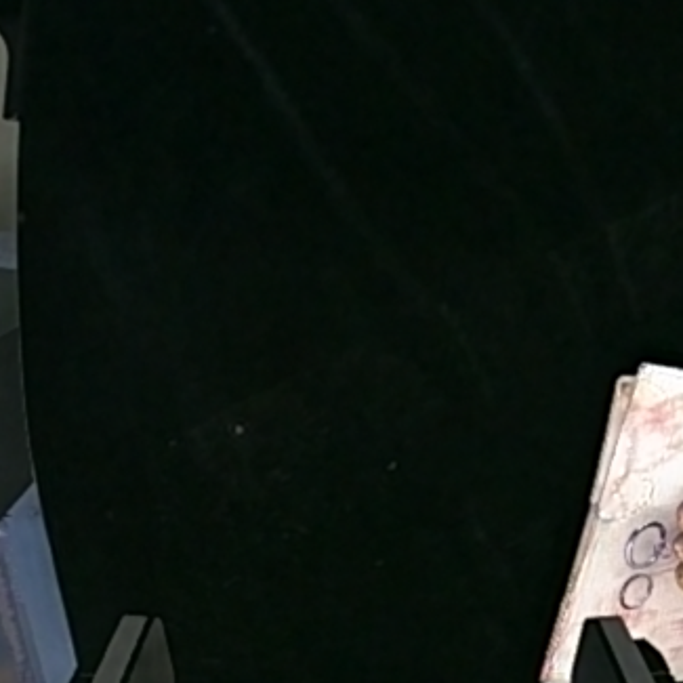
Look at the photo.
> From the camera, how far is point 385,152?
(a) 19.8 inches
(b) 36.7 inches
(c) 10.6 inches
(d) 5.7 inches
(c) 10.6 inches
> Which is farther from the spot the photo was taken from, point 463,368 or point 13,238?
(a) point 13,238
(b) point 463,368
(a) point 13,238
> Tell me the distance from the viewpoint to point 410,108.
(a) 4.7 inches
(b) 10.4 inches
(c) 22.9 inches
(b) 10.4 inches
